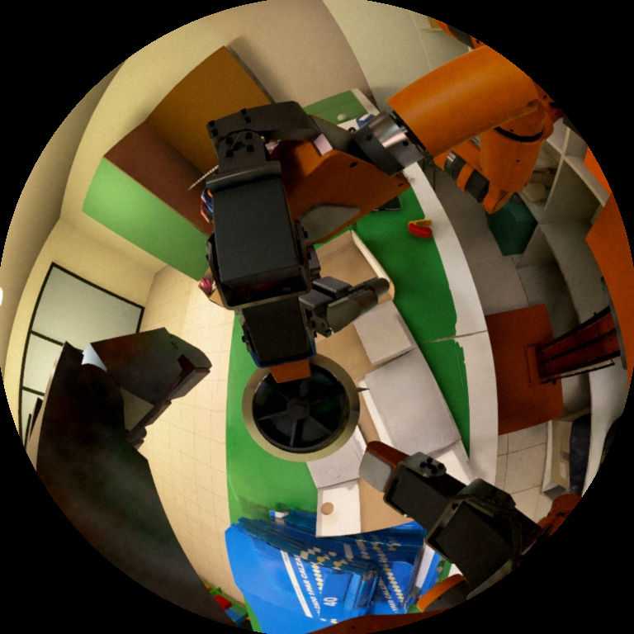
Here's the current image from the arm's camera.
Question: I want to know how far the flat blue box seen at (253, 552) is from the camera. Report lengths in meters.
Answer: 0.251 m

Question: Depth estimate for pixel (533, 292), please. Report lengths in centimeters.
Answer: 95.6 cm

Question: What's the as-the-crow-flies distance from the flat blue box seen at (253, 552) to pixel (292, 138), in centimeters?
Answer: 60.7 cm

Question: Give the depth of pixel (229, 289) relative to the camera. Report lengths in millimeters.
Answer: 102 mm

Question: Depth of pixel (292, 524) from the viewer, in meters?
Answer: 0.339 m

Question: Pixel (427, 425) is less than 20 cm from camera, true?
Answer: no

